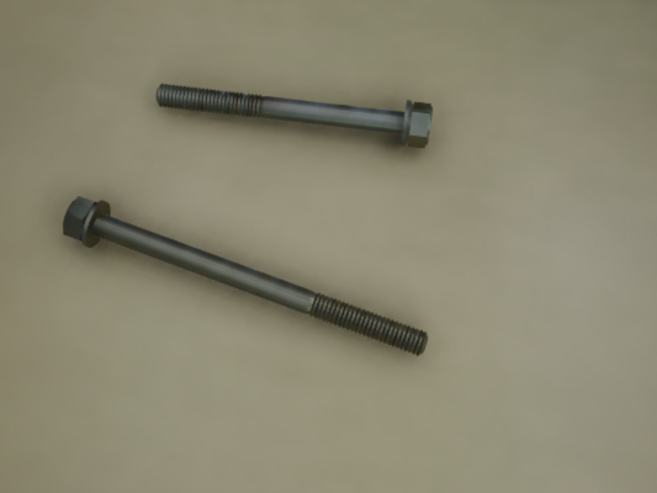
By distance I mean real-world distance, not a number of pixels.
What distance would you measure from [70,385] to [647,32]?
0.141m

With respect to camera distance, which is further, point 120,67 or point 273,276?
point 120,67

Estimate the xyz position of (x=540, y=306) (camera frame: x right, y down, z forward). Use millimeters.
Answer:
(41, 11, 133)

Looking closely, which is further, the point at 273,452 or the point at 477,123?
the point at 477,123

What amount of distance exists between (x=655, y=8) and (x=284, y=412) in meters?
0.120

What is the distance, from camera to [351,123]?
140mm

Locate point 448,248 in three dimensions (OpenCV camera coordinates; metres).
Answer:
(0.024, 0.000, 0.137)

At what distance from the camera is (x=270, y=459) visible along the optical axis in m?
0.124

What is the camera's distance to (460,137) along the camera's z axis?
5.72 inches

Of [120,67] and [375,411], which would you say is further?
[120,67]

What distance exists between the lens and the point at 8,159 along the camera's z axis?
5.64 inches

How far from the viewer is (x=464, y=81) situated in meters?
0.150

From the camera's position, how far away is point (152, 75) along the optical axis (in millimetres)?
150

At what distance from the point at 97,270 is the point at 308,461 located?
0.178 ft

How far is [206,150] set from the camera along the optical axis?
144mm

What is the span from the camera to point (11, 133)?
0.145 metres

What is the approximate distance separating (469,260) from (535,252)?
1.3 centimetres
